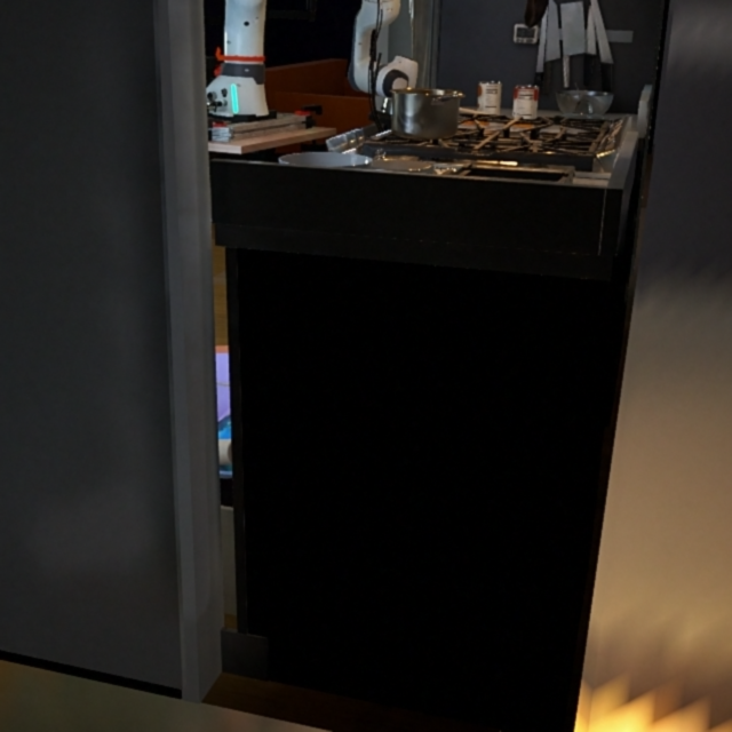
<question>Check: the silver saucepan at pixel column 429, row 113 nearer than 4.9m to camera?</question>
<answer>yes</answer>
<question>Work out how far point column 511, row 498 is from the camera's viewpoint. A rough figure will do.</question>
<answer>1.6m</answer>
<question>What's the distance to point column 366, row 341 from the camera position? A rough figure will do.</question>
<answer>1.6m</answer>
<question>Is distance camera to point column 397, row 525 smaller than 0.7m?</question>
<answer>no</answer>
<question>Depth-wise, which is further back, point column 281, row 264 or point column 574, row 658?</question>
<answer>point column 574, row 658</answer>
